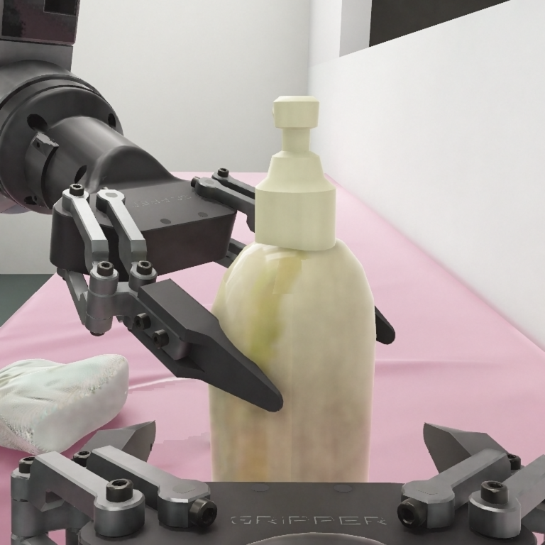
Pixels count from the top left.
What is the full left/right, up/down, forward/back move of the jaws toward point (125,153), in m? Roughly is fine. Number only. Positive means right and down and forward.
Answer:
(-0.07, -0.11, +0.02)
Which direction and how far sideways to align the fingertips with point (86,406), in m? Roughly is fine. Number only. Positive means right.
Answer:
-0.19
Work out whether, in its camera frame, the gripper shifts up or down to point straight at point (180,203).
Answer:
up
How far forward, along the gripper's axis, is point (86,406) from the tips of the jaws, in m? Roughly is fine. Number only.
Answer:
0.33
